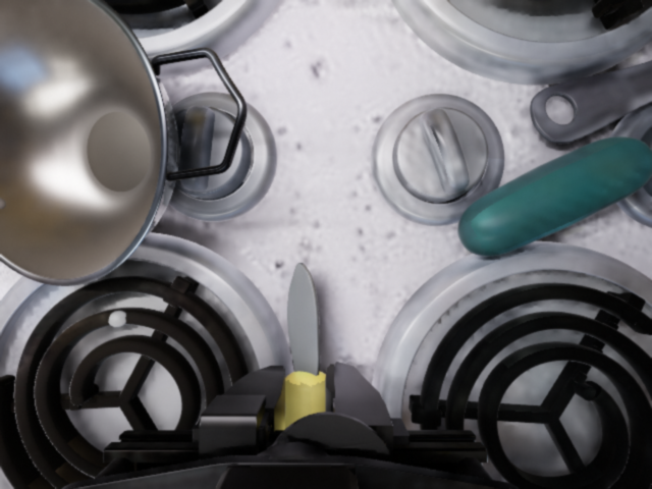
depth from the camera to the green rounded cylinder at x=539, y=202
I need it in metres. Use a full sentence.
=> The distance between the lens and the green rounded cylinder at x=539, y=202 is 0.12 metres.
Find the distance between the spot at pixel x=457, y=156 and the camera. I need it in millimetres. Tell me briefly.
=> The spot at pixel x=457, y=156 sits 129 millimetres from the camera.
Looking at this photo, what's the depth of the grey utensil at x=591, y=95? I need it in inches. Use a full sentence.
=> In this image, the depth of the grey utensil at x=591, y=95 is roughly 6 inches.
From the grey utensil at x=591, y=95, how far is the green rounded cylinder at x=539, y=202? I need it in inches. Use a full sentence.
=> From the grey utensil at x=591, y=95 to the green rounded cylinder at x=539, y=202 it is 2 inches.
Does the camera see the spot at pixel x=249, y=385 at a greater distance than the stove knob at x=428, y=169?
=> nope
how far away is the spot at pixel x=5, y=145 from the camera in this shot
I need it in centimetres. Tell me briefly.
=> The spot at pixel x=5, y=145 sits 14 centimetres from the camera.
